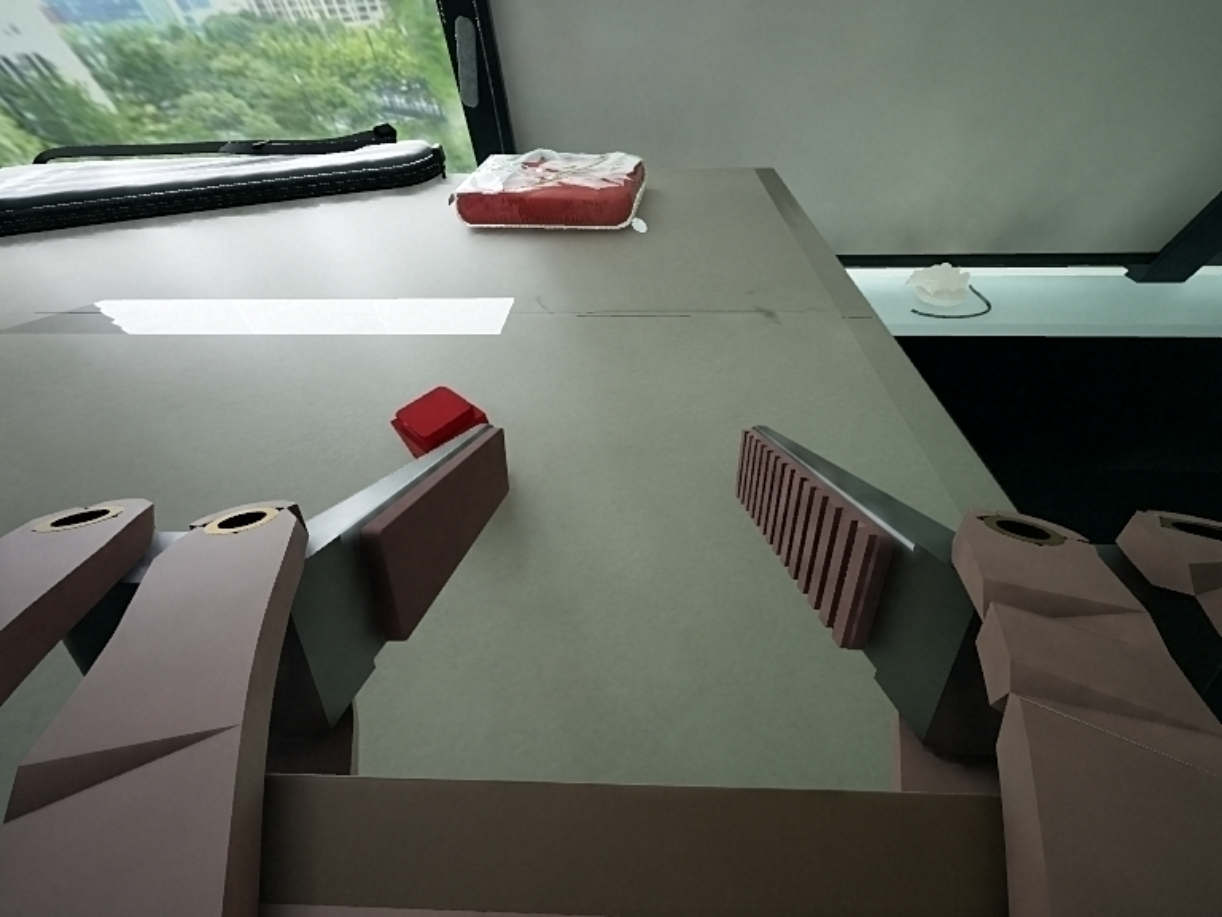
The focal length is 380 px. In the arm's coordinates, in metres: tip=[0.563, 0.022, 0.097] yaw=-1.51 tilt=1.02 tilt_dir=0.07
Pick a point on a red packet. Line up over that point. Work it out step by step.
Red packet: at (489, 188)
Going straight down, the gripper lands at: (623, 559)
Offset right in the picture ≈ -0.144 m
Offset up in the picture ≈ 0.405 m
Picture right, in the arm's axes = (cos(yaw), sin(yaw)) = (cos(-1.51), sin(-1.51)) = (0.061, -0.998)
Picture up, in the arm's axes = (-sin(yaw), cos(yaw)) = (0.998, 0.061)
Move = offset right × picture right + offset up × picture up = -0.144 × (0.061, -0.998) + 0.405 × (0.998, 0.061) = (0.395, 0.168) m
Goal = tip + move = (0.563, 0.022) + (0.395, 0.168) = (0.958, 0.190) m
Distance to move = √(0.395² + 0.168²) = 0.429 m
Already lined up (within 0.02 m)? 0.429 ≥ 0.02, so no
